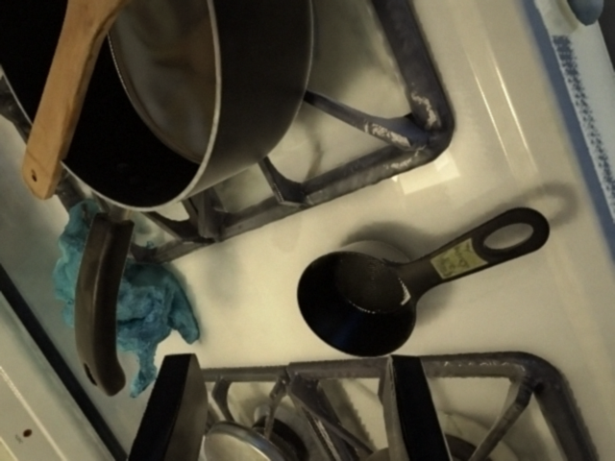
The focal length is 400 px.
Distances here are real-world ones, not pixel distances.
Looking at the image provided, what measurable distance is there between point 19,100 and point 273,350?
0.292 metres

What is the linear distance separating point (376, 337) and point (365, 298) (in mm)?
32

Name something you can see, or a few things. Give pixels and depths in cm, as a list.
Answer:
- burner grate (429, 134): 22.4 cm

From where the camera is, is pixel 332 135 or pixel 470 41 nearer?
pixel 470 41

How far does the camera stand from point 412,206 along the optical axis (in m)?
0.259

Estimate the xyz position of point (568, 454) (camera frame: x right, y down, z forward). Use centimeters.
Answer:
(17.2, 14.8, 26.4)

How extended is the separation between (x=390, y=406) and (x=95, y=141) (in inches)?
10.50

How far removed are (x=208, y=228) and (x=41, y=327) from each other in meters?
0.320

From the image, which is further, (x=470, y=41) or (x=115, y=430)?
(x=115, y=430)

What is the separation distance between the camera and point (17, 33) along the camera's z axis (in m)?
0.247

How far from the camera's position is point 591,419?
0.835ft

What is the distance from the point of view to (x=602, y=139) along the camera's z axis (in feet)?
0.741

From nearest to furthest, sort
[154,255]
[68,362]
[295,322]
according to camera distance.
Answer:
1. [295,322]
2. [154,255]
3. [68,362]

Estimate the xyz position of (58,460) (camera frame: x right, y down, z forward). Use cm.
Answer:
(-27.5, 25.3, 44.1)

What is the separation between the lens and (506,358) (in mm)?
261

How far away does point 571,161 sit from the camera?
0.198 metres

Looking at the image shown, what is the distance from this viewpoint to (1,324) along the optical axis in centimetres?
42.6

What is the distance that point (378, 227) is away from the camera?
0.279 meters
